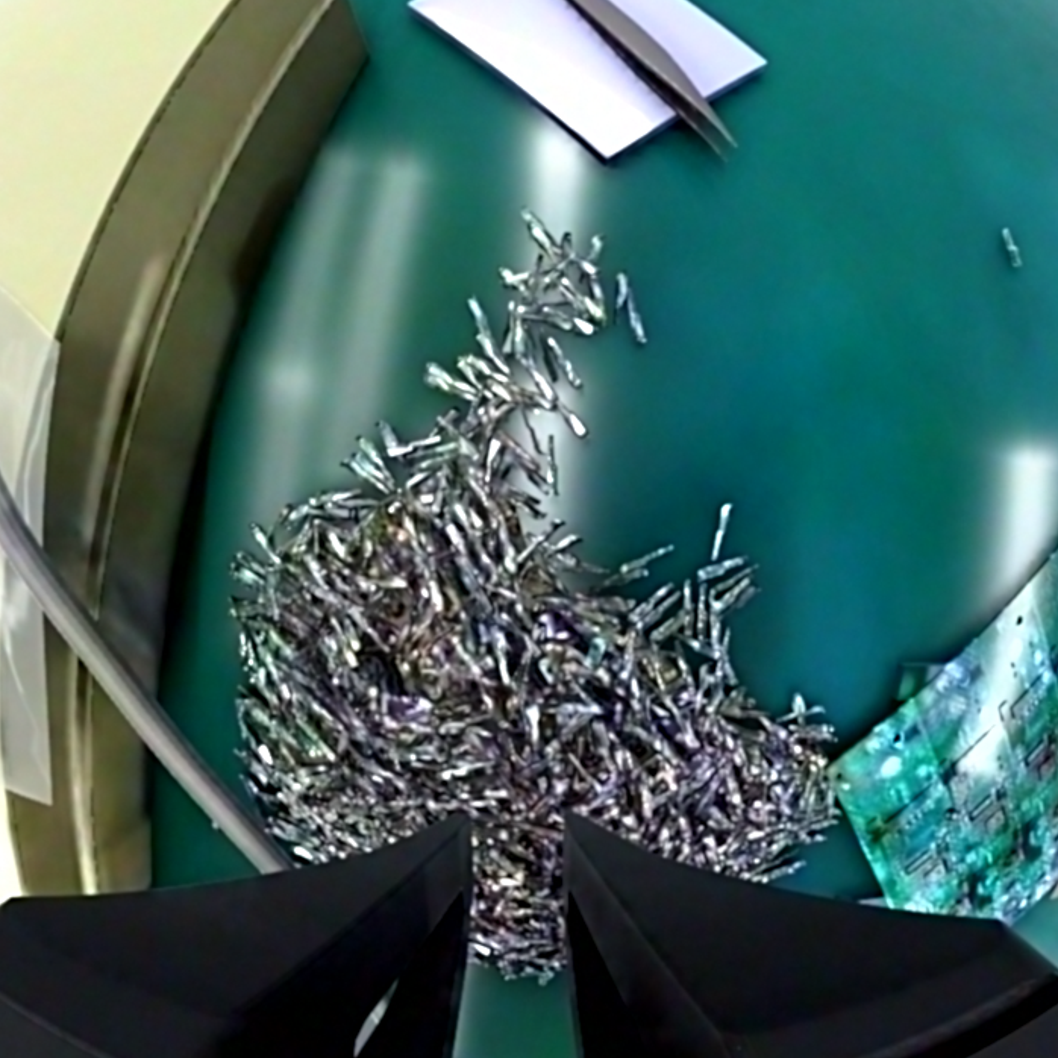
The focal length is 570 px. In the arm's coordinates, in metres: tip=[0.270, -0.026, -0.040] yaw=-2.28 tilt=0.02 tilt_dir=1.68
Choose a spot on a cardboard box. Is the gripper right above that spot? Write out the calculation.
Cardboard box: at (197, 282)
Going straight down, the gripper lands at: (524, 752)
Error right in the picture ≈ -0.076 m
Error up in the picture ≈ 0.109 m
Picture right, in the arm's axes = (cos(yaw), sin(yaw)) = (cos(-2.28), sin(-2.28)) = (-0.651, -0.759)
Picture up, in the arm's axes = (-sin(yaw), cos(yaw)) = (0.759, -0.651)
Move = error right × picture right + error up × picture up = -0.076 × (-0.651, -0.759) + 0.109 × (0.759, -0.651) = (0.132, -0.013) m
Goal = tip + move = (0.270, -0.026) + (0.132, -0.013) = (0.402, -0.039) m
Distance to move = √(0.132² + (-0.013)²) = 0.133 m
Lined up (within 0.02 m)? 0.133 ≥ 0.02, so no
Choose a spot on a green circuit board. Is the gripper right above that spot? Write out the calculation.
Green circuit board: at (1054, 693)
Going straight down, the gripper lands at: (524, 752)
Error right in the picture ≈ 0.175 m
Error up in the picture ≈ -0.007 m, after correcting for the viewing angle (in raw pixels, the point is above the landing spot)
Picture right, in the arm's axes = (cos(yaw), sin(yaw)) = (cos(-2.28), sin(-2.28)) = (-0.651, -0.759)
Picture up, in the arm's axes = (-sin(yaw), cos(yaw)) = (0.759, -0.651)
Move = error right × picture right + error up × picture up = 0.175 × (-0.651, -0.759) + (-0.007) × (0.759, -0.651) = (-0.119, -0.128) m
Goal = tip + move = (0.270, -0.026) + (-0.119, -0.128) = (0.151, -0.154) m
Distance to move = √((-0.119)² + (-0.128)²) = 0.175 m
Lined up (within 0.02 m)? 0.175 ≥ 0.02, so no
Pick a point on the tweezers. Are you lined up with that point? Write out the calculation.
Tweezers: at (611, 29)
Going straight down, the gripper lands at: (524, 752)
Error right in the picture ≈ 0.024 m
Error up in the picture ≈ 0.192 m
Picture right, in the arm's axes = (cos(yaw), sin(yaw)) = (cos(-2.28), sin(-2.28)) = (-0.651, -0.759)
Picture up, in the arm's axes = (-sin(yaw), cos(yaw)) = (0.759, -0.651)
Move = error right × picture right + error up × picture up = 0.024 × (-0.651, -0.759) + 0.192 × (0.759, -0.651) = (0.130, -0.143) m
Goal = tip + move = (0.270, -0.026) + (0.130, -0.143) = (0.400, -0.169) m
Distance to move = √(0.130² + (-0.143)²) = 0.193 m
Lined up (within 0.02 m)? 0.193 ≥ 0.02, so no
